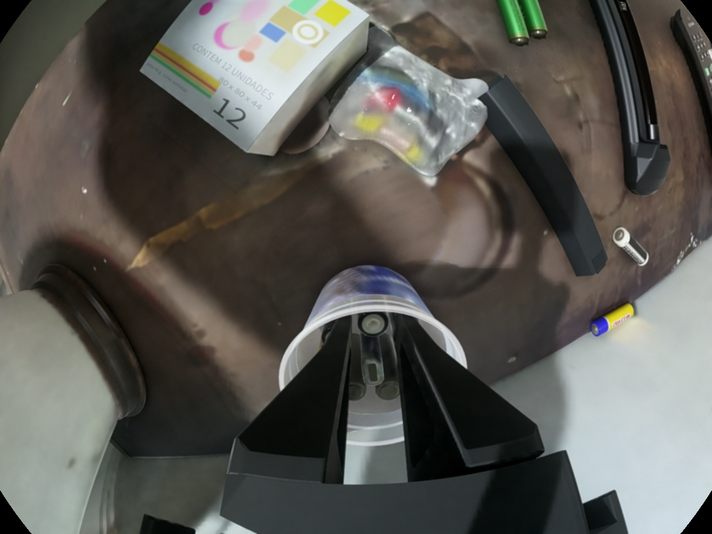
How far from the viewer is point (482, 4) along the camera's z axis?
0.117 metres

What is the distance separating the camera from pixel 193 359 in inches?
7.82

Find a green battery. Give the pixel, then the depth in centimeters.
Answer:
(514, 24), 11.1 centimeters

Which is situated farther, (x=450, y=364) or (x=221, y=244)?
(x=221, y=244)

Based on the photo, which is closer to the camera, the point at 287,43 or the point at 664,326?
the point at 287,43

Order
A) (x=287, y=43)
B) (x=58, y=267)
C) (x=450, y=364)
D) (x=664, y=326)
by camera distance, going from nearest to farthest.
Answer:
1. (x=450, y=364)
2. (x=287, y=43)
3. (x=664, y=326)
4. (x=58, y=267)

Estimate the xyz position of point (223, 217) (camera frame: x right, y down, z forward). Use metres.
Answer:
(-0.081, -0.030, 0.163)

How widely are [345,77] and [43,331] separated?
27.4 cm

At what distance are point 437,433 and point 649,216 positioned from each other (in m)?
0.272

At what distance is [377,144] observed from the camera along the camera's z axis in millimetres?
150

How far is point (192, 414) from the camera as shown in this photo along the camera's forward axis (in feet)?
0.729

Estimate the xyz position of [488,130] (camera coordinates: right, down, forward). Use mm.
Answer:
(78, -80, 146)

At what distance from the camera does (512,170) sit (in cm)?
15.3

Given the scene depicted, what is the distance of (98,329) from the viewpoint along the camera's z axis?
0.566 feet

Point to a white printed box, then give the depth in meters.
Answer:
(208, 63), 0.095 meters

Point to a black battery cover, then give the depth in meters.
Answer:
[519,115], 0.130 meters

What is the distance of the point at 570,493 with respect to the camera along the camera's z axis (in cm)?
3.2

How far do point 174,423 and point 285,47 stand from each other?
12.93 inches

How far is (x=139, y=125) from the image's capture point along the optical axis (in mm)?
140

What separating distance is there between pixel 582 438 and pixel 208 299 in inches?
10.61
